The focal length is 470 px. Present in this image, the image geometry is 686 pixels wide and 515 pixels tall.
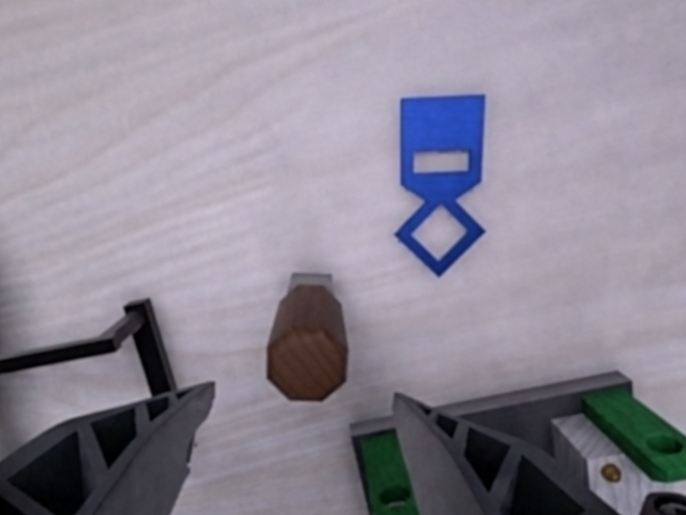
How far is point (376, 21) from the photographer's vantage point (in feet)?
0.640

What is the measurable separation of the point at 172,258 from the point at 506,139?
0.153 m

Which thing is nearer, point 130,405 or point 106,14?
point 130,405

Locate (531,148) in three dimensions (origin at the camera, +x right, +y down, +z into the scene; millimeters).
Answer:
(78, -45, 208)

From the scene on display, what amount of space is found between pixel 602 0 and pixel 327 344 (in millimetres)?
175

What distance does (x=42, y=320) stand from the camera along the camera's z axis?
211 mm

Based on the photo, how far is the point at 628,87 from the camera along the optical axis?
205 millimetres

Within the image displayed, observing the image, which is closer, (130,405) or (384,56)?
(130,405)

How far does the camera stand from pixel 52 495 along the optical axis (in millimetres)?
69

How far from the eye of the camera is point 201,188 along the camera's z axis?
20.3 cm

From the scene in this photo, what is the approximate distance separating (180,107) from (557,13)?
0.155m

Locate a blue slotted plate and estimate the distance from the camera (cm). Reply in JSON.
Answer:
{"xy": [432, 129], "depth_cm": 20.1}

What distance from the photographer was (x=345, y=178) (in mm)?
206

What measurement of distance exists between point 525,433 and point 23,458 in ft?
0.692

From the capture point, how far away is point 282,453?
23.0cm

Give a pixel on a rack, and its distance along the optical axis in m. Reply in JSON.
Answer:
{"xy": [151, 354], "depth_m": 0.208}

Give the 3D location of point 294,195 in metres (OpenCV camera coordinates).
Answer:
(-0.022, -0.026, 0.206)

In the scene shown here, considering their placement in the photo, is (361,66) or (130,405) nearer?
(130,405)

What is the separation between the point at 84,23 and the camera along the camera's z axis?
18.9 centimetres
